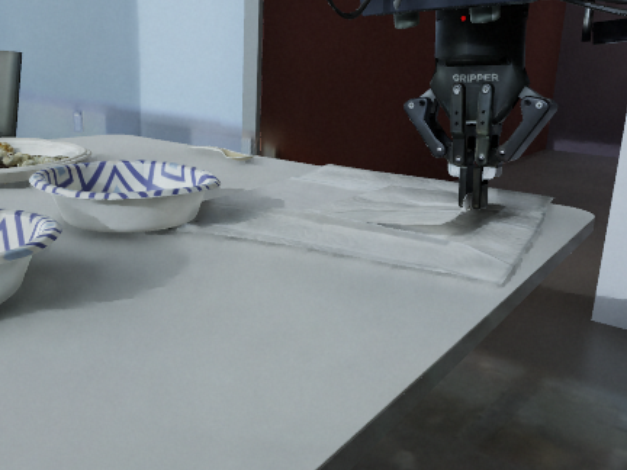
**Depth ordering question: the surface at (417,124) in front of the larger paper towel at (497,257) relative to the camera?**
no

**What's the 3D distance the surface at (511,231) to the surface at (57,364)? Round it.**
15 inches

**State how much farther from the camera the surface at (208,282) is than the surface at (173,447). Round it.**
6 inches

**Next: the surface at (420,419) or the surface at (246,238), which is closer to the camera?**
the surface at (246,238)

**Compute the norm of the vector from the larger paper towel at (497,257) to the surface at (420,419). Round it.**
48 inches

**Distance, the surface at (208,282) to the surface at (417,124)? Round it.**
10 inches

